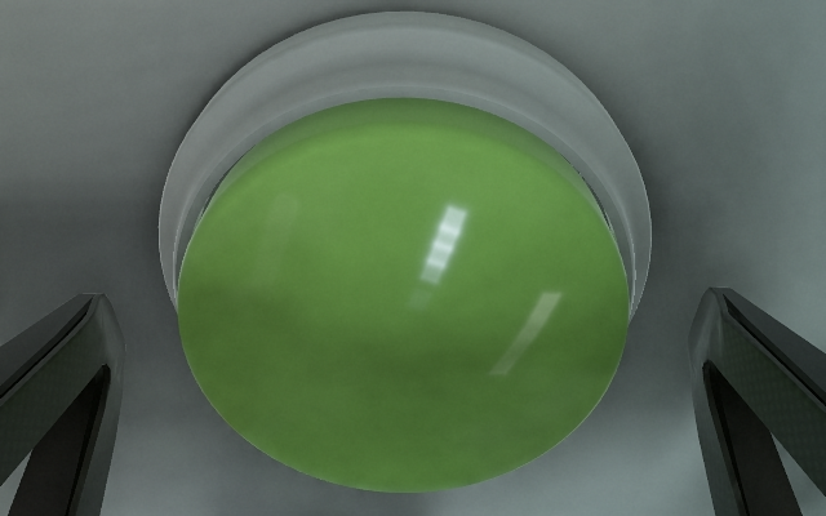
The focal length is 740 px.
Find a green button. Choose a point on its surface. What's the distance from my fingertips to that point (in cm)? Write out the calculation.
Where the fingertips would meet: pixel (410, 329), depth ~ 12.3 cm
Green button: pixel (320, 240), depth ~ 10.0 cm
Ahead = object depth - fingertip depth = 10.0 - 12.3 = -2.3 cm
Right of the fingertips ~ -1.2 cm
Down from the fingertips ~ -1.4 cm
Total distance = sqrt(ahead**2 + right**2 + down**2) = sqrt((-2.3)**2 + (-1.2)**2 + (-1.4)**2) = 2.9 cm
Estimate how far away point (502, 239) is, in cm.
10.0
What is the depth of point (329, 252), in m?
0.100
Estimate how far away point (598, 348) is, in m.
0.112
